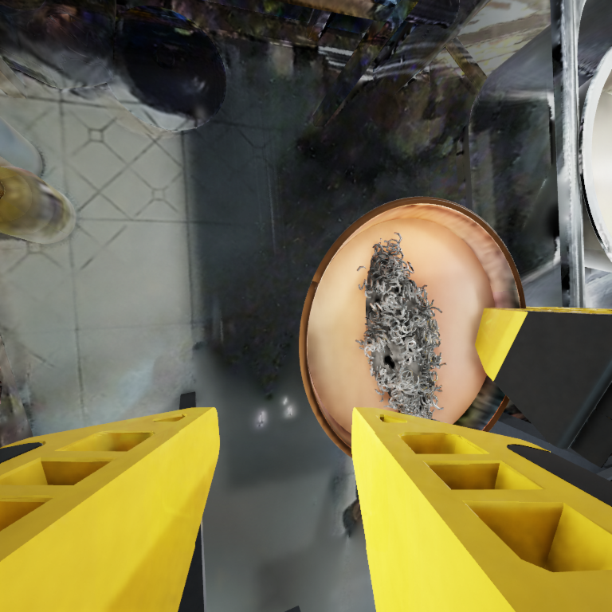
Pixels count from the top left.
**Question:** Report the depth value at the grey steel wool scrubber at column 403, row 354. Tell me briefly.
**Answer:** It's about 13.6 cm away.

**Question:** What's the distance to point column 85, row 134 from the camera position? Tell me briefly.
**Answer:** Maybe 83.5 cm.

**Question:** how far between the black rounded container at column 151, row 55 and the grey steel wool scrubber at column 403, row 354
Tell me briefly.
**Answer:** The distance is about 100.3 cm.

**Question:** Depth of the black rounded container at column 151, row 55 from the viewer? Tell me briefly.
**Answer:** 78.1 cm from the camera.

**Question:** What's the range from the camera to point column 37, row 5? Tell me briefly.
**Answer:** It's 68.8 cm away.

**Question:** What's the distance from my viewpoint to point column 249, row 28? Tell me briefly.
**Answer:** The camera is 96.2 cm from point column 249, row 28.

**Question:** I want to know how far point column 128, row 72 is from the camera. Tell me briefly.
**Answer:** About 77.4 cm.

